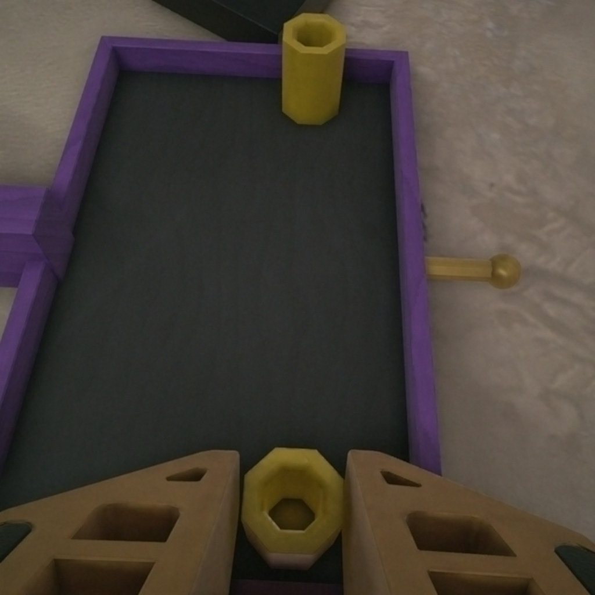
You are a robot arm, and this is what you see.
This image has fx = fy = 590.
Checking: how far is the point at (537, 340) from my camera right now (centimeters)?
About 15.0 cm.
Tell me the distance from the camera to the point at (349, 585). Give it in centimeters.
About 8.4 cm.
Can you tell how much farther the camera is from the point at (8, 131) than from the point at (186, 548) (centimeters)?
About 10.0 cm.
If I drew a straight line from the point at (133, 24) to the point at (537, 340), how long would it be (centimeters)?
About 14.8 cm.
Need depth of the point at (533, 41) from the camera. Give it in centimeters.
About 18.4 cm.
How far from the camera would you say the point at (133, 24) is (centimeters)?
About 17.7 cm.
